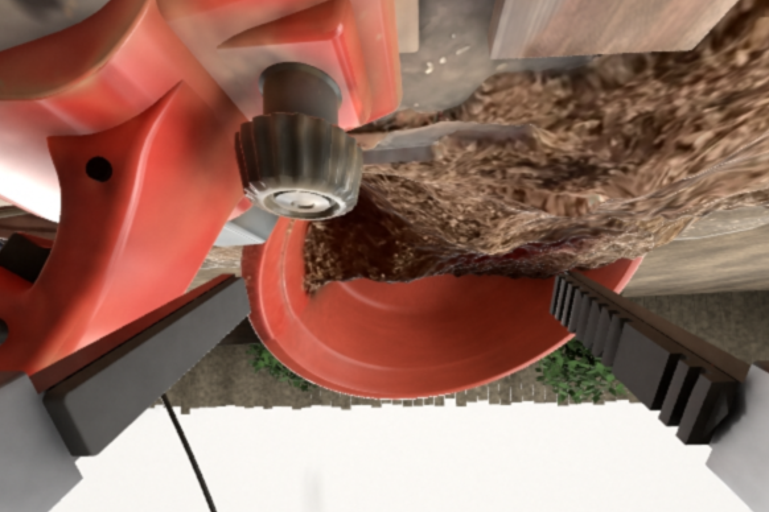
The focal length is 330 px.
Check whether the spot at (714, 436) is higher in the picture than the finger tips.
No
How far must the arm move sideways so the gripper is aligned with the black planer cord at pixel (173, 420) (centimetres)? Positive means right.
-28.6
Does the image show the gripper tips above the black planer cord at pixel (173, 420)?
Yes
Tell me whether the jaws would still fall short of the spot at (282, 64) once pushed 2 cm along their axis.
Yes
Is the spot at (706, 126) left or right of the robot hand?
right
